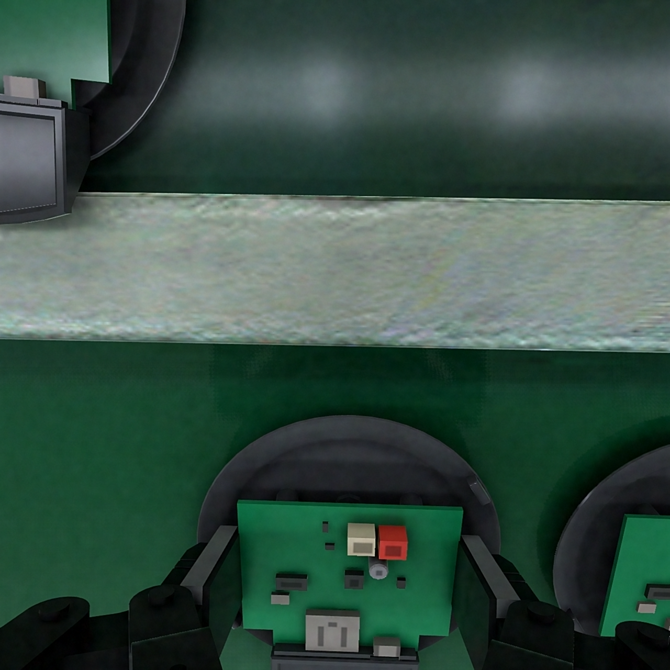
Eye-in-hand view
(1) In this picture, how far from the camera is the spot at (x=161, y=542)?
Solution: 16.6 centimetres
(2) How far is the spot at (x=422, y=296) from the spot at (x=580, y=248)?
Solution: 4.1 centimetres
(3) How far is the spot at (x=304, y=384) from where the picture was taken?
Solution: 14.8 centimetres
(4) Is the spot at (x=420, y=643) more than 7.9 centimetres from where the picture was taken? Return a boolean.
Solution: true
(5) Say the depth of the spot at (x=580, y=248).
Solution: 12.4 centimetres
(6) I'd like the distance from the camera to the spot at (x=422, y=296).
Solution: 13.0 centimetres
